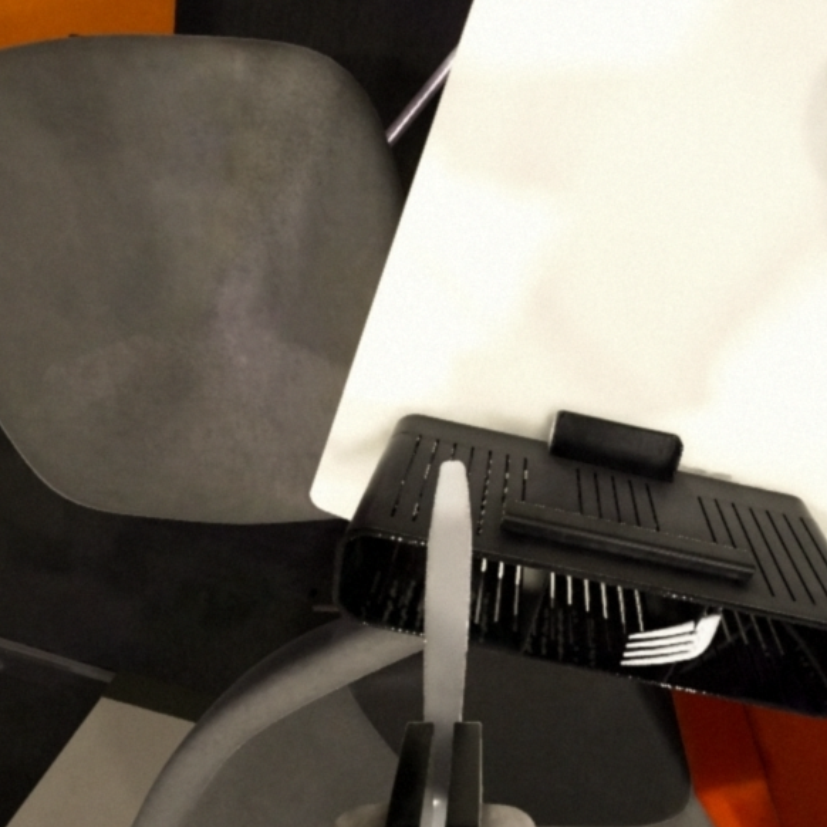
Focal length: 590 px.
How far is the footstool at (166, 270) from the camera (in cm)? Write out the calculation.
Real span ≈ 49.9 cm
Edges: (158, 516), (175, 34)
Apparent span = sqrt((175 - 158)^2 + (516 - 34)^2) = 482 px
Distance = focal length * real span / apparent span = 590 * 49.9 / 482 = 61.1 cm
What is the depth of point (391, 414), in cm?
35.3
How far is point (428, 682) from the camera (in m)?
0.160
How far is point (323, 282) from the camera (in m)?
0.574
